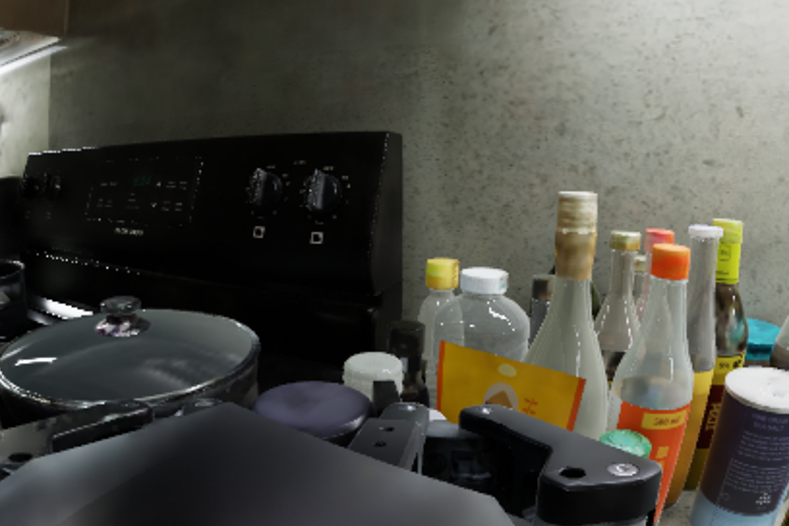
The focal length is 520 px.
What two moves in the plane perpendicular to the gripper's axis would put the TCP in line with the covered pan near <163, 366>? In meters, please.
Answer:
0.140 meters to the left, 0.038 meters down
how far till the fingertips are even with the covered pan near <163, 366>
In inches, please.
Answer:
~9.0 inches
